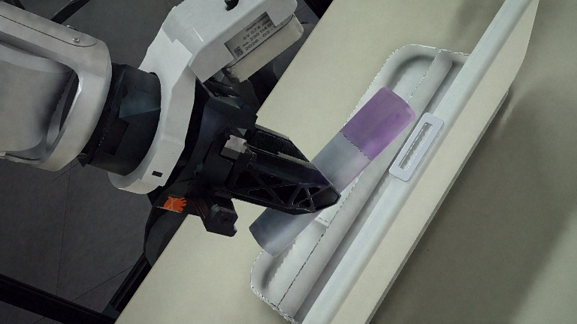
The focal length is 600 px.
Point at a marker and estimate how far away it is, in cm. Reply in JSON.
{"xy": [337, 162], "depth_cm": 33.0}
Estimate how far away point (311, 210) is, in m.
0.320
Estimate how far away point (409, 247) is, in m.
0.325
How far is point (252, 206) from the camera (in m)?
0.451
